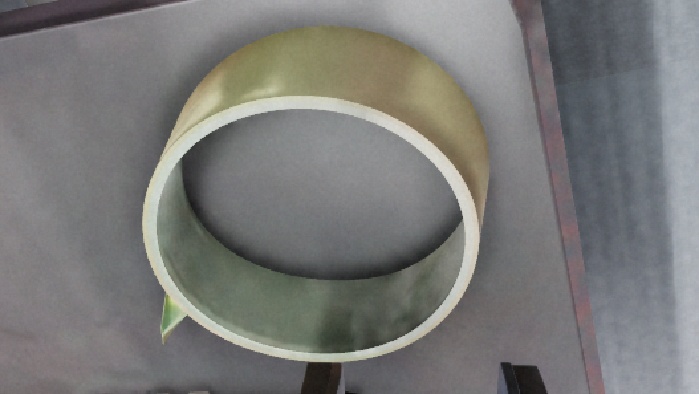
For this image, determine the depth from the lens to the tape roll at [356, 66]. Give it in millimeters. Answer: 219 mm
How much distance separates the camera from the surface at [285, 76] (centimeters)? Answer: 21.6 cm
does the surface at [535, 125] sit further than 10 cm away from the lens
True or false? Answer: true
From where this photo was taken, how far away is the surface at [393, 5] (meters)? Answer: 0.223 m
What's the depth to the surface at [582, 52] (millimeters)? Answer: 1160 mm
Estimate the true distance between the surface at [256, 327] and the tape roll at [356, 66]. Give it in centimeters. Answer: 8.0 cm
